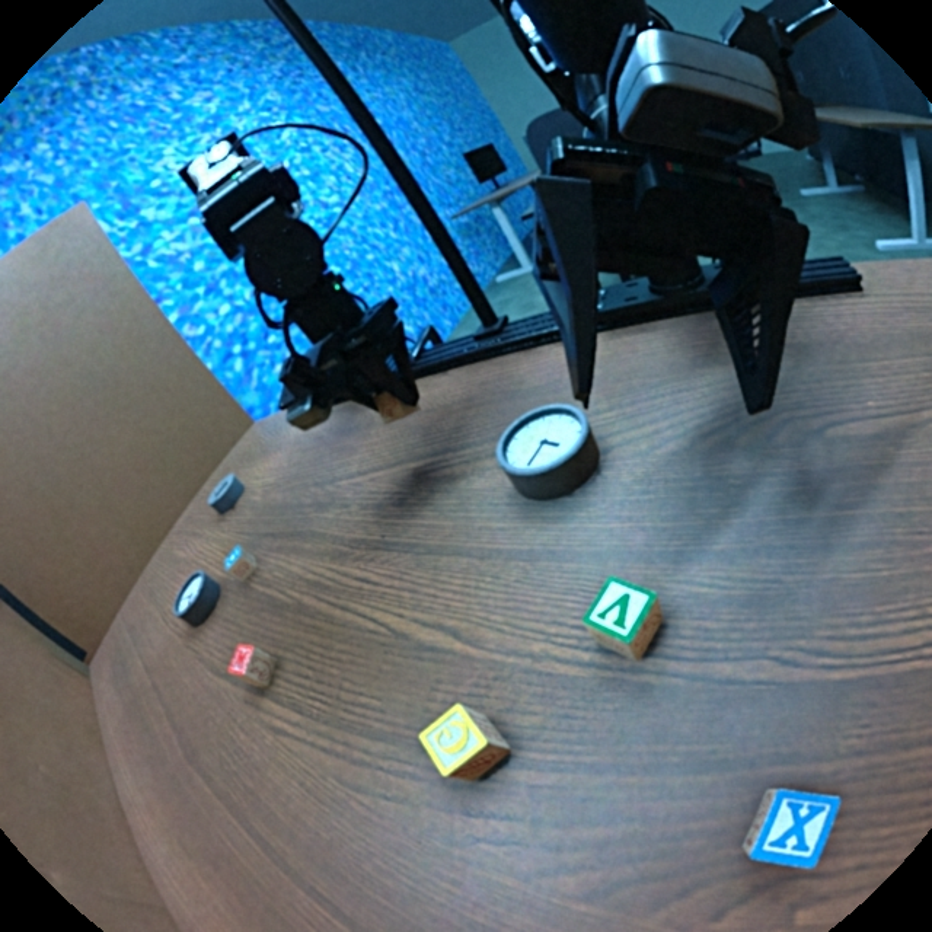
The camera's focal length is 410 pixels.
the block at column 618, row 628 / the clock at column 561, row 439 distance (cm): 16
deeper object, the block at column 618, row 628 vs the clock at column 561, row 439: clock
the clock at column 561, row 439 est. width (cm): 7
